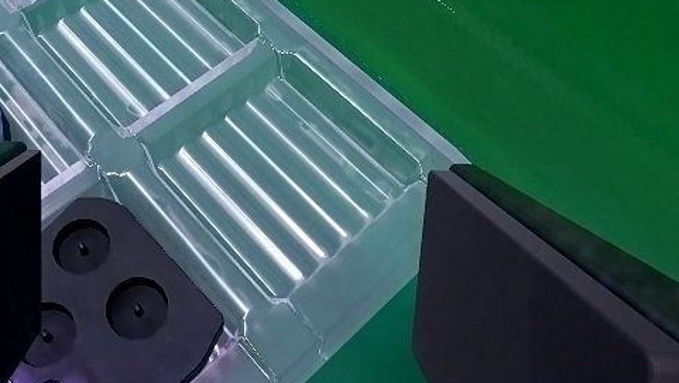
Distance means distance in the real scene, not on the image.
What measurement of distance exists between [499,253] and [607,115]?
138 millimetres

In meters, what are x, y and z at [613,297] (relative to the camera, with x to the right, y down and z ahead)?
(0.021, 0.008, 0.057)

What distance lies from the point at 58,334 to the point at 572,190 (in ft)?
0.432

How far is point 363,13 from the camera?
0.199 metres

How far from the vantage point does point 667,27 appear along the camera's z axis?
21.3cm

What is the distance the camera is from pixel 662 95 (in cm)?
20.1

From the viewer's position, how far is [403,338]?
154mm

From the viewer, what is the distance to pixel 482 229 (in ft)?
0.253

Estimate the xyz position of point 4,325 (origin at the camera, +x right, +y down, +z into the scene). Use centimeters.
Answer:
(-4.3, 1.7, 7.8)

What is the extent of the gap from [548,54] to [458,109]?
0.118 ft

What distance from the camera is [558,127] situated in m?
0.190

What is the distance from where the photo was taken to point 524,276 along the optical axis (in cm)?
6.7

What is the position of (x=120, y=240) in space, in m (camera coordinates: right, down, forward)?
(-0.049, 0.011, 0.141)

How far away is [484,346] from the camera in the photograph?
0.076 m

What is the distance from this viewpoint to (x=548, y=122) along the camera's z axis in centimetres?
19.1
